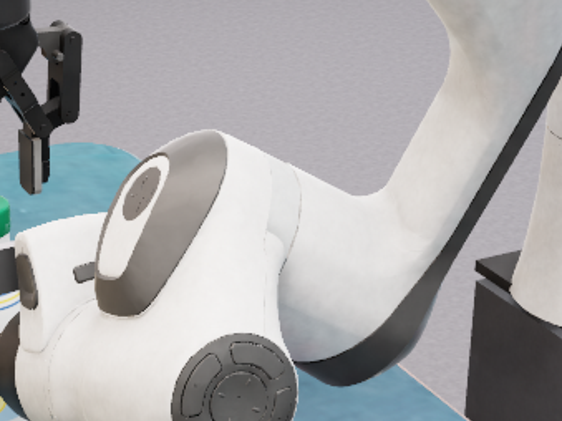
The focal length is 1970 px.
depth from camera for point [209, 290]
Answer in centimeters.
The depth is 98.1cm.
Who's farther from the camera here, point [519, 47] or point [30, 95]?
Point [30, 95] is further.
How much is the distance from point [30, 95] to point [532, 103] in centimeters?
Around 32.6cm.
